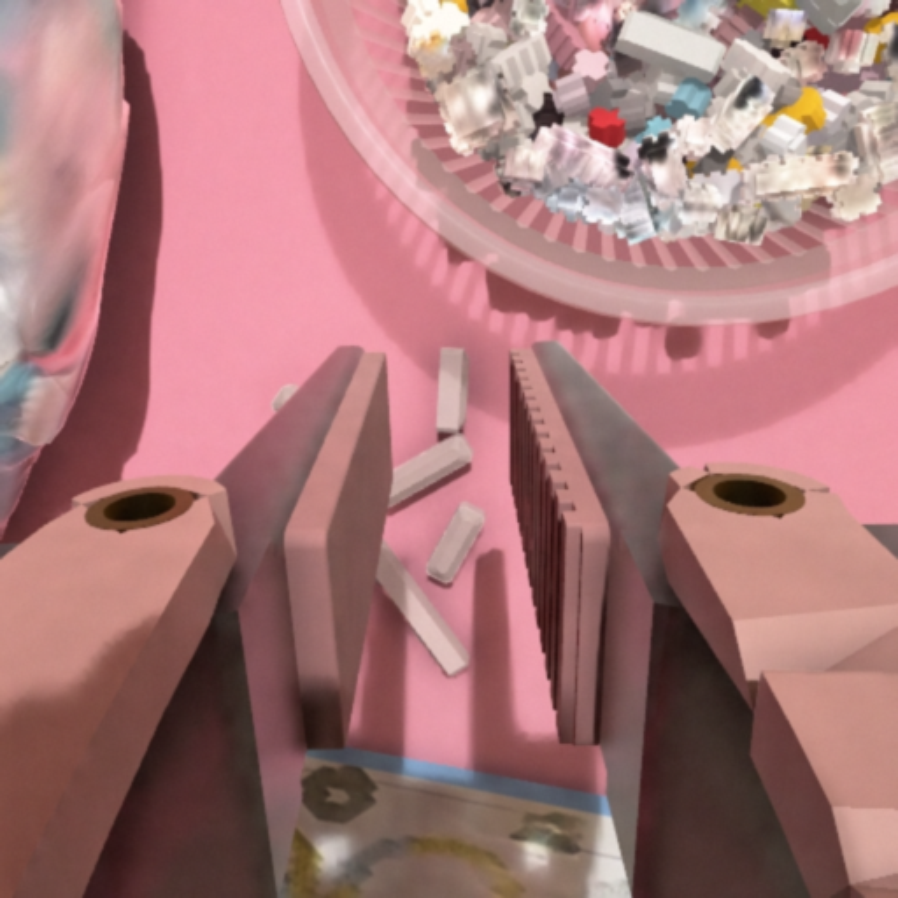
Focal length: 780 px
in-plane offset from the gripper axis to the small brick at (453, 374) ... 0.1 centimetres right, then 1.4 centimetres down
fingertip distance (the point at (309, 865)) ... 16.8 centimetres
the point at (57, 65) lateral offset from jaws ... 7.6 centimetres left
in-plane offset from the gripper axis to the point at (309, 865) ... 3.9 centimetres left, then 15.2 centimetres down
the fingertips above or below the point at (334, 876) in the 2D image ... above
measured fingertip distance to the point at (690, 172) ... 9.0 centimetres
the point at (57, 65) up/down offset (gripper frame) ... 5.1 centimetres up
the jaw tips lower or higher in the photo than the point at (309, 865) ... higher
